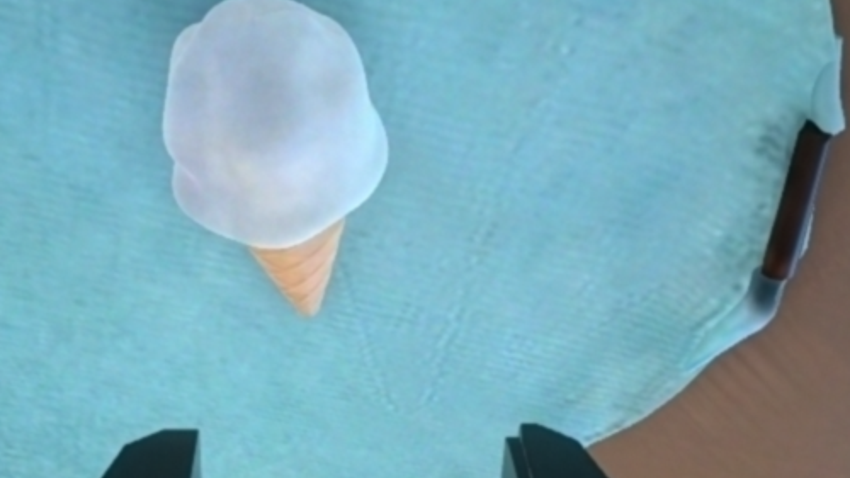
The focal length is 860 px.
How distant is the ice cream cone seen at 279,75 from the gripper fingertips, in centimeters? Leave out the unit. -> 6.8
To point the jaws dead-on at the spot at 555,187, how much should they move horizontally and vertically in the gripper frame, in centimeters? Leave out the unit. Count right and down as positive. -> +4.8, -2.5
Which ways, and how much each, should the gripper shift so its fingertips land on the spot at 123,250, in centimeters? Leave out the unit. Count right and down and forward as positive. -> -5.4, -0.5, +6.7
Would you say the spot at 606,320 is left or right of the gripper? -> right
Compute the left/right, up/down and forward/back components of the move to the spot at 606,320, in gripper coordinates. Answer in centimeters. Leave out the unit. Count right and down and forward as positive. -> +6.7, +1.4, +6.6
